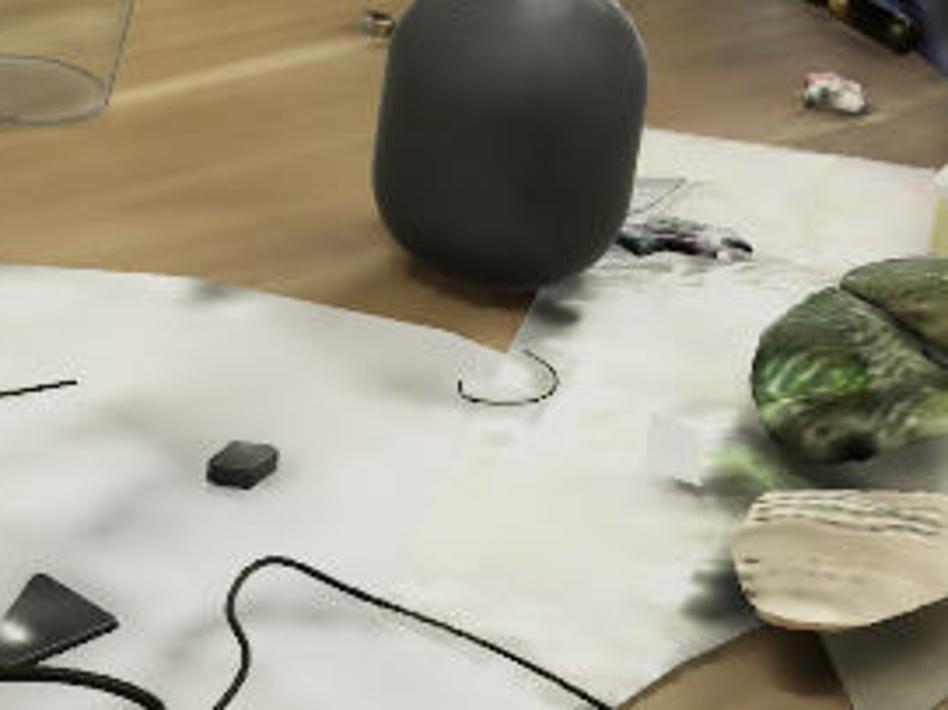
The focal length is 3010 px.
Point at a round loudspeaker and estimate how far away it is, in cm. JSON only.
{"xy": [467, 183], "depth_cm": 103.4}
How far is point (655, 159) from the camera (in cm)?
120.1
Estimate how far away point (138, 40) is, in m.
1.255
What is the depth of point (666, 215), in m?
1.151
